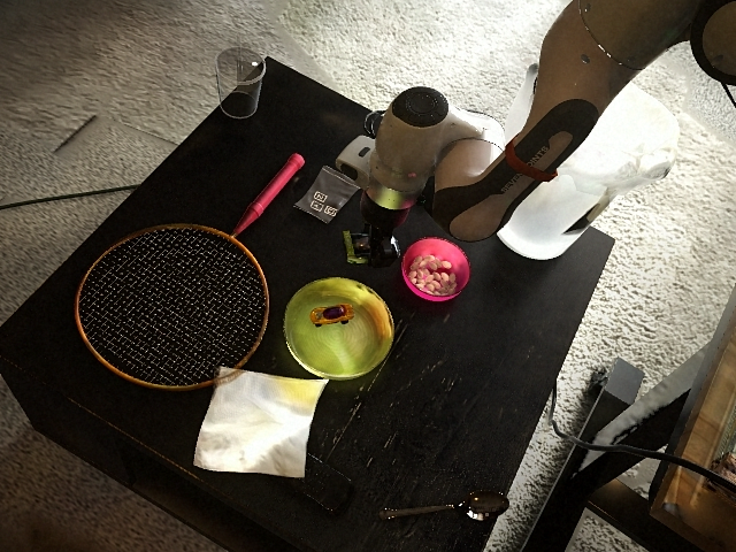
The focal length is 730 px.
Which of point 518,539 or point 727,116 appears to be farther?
point 727,116

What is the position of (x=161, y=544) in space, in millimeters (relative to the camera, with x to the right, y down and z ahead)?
(-386, 502, 1366)

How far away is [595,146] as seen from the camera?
1.074 metres

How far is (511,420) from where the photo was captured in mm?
1187

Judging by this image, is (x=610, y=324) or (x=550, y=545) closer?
(x=550, y=545)

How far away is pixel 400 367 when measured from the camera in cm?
120.2

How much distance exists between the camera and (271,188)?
131.6 cm

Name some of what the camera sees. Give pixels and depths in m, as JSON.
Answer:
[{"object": "clear plastic cup", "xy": [246, 74], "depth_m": 1.339}, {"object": "translucent plastic bag", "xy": [330, 200], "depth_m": 1.348}, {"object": "pink bowl", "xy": [426, 248], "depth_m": 1.315}, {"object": "yellow-green bowl", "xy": [321, 358], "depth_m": 1.183}, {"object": "white rumpled sheet", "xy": [243, 442], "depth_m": 1.069}, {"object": "black remote", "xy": [334, 491], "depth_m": 1.060}]

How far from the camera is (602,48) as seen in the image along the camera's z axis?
0.773 m

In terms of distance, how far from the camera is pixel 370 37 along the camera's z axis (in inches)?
87.15

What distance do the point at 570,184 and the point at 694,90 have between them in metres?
1.471

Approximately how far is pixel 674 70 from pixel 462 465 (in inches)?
70.67

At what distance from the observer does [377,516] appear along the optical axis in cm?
107.0

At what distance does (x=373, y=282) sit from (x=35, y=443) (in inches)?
29.21

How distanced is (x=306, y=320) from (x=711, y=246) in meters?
1.317

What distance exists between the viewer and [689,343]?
5.970 feet

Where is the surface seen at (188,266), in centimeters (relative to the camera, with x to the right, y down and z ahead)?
(-30.4, -1.6, 123.3)

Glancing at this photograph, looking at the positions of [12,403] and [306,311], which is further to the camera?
[12,403]
